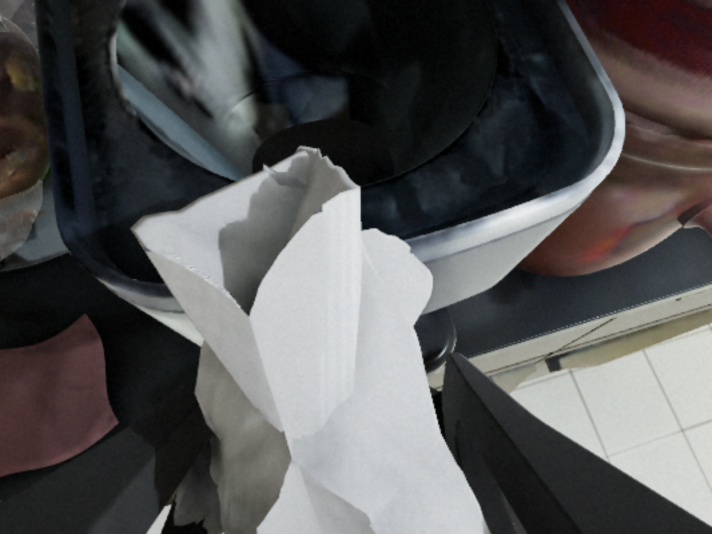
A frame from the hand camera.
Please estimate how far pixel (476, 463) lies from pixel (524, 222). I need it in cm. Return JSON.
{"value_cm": 5.6}
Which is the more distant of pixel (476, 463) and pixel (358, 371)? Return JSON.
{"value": "pixel (476, 463)"}
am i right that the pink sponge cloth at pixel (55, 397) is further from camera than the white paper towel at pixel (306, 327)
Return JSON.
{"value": true}
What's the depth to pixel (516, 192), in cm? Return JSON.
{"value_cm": 12.9}
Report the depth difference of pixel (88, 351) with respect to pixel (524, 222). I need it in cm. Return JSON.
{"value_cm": 23.0}
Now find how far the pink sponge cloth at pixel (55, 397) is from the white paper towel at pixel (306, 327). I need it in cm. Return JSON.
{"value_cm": 35.8}
